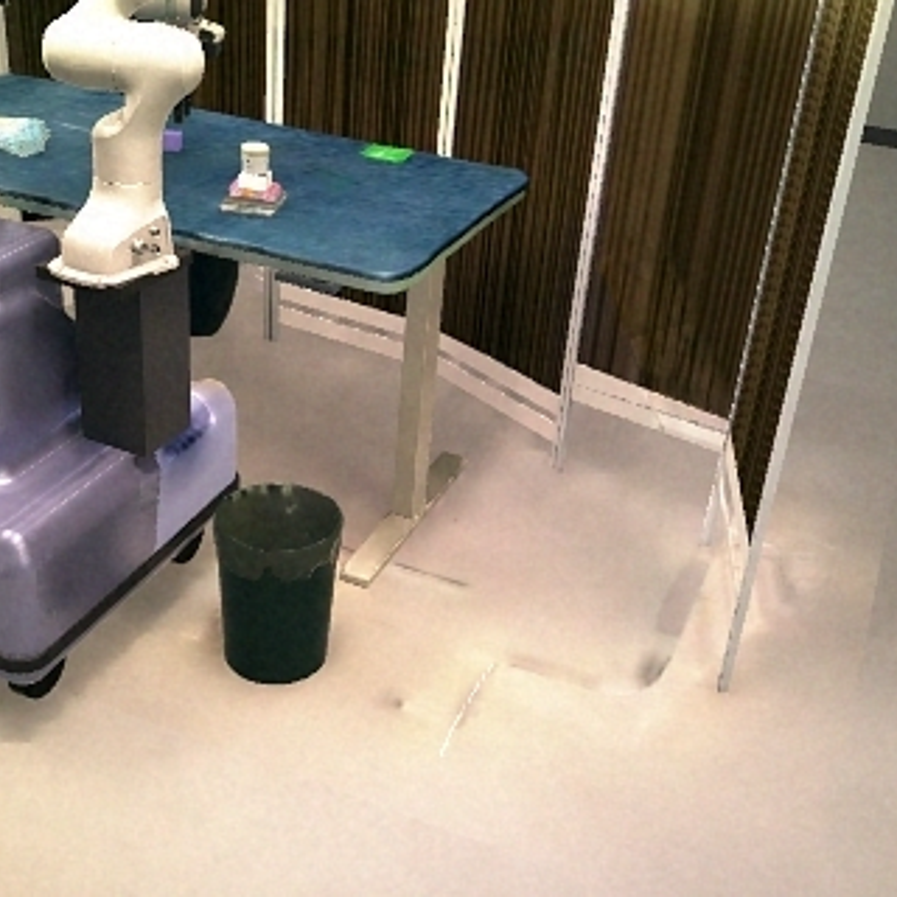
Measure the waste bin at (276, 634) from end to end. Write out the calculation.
True size ~ 37.3 cm
Opposite edges: (278, 482), (278, 683)
Apparent size = 683 - 482 = 201 px
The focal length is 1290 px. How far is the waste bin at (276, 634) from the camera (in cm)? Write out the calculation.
Depth = focal length * true size / apparent size = 1290 * 37.3 / 201 = 239.4 cm
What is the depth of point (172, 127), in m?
2.942
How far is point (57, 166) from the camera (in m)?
2.641
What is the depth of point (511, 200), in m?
2.736
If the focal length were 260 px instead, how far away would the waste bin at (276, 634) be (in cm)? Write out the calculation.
Depth = focal length * true size / apparent size = 260 * 37.3 / 201 = 48.2 cm
